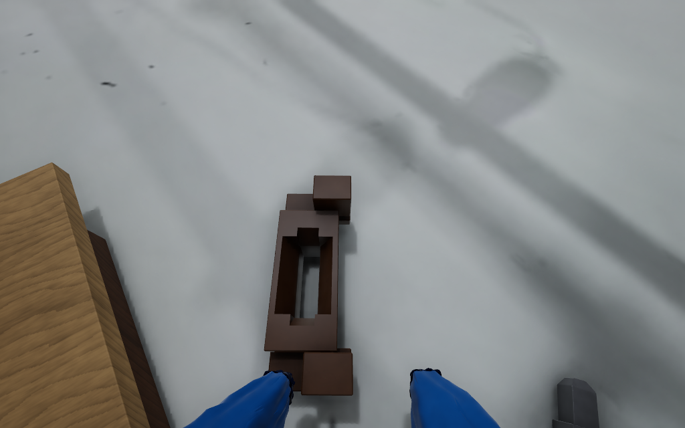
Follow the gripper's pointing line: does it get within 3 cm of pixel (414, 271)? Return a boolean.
False
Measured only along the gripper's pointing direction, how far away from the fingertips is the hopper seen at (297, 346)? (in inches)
Roughly 0.7 in ahead of the tips.
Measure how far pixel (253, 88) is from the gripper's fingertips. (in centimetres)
I'd put it at 18.6 cm.
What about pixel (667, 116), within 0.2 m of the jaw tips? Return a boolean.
False
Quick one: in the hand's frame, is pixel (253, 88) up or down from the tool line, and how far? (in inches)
Move 5.3 in up.
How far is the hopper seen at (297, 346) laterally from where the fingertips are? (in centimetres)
Around 1.6 cm left.
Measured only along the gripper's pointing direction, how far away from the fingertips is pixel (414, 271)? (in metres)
0.058 m.
